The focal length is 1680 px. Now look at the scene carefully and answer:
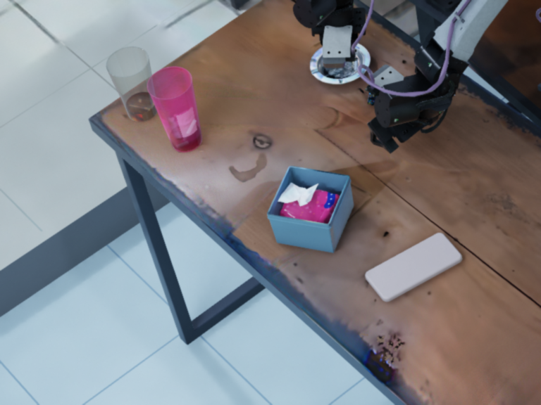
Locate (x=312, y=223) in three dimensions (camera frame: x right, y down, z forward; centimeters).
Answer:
(7.3, 3.8, 294.1)

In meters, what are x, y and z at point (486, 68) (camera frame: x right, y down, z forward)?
(0.469, -0.292, 3.654)

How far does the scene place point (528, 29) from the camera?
3.709 meters

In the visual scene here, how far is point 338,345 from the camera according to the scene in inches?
112.78

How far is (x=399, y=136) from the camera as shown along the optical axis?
116.78 inches

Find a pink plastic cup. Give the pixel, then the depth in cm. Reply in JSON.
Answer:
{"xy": [177, 110], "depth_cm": 311.7}

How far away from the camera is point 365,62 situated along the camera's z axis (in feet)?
10.728

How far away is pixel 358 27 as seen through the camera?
3.158 m

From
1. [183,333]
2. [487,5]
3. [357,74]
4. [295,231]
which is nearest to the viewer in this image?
[487,5]

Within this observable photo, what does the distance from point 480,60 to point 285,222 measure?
898mm

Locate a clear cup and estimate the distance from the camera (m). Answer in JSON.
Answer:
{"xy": [137, 106], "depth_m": 3.253}

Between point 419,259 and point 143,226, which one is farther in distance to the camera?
point 143,226

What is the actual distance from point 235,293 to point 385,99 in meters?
1.133

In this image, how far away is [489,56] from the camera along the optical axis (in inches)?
144.74

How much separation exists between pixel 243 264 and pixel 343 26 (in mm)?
493

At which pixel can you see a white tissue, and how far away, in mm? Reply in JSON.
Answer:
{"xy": [288, 195], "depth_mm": 3001}

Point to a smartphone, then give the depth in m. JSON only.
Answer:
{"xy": [411, 266], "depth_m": 2.931}

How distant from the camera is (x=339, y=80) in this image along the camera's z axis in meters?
3.250

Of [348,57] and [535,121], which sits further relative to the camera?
[535,121]

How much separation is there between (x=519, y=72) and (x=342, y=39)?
635 millimetres

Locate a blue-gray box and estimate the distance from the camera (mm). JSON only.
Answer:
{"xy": [318, 240], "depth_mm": 2978}

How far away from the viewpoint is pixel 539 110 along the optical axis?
3.548 meters
